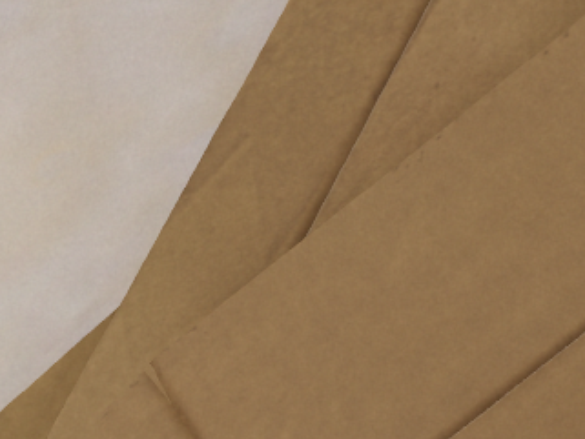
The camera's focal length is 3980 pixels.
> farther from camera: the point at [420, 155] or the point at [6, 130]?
the point at [6, 130]
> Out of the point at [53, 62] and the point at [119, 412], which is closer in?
the point at [119, 412]
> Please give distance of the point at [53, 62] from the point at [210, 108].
~5.0 cm
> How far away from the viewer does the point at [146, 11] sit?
~80.3 cm
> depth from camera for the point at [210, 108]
~77.2 cm
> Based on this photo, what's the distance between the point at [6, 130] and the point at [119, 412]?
~13.3 cm
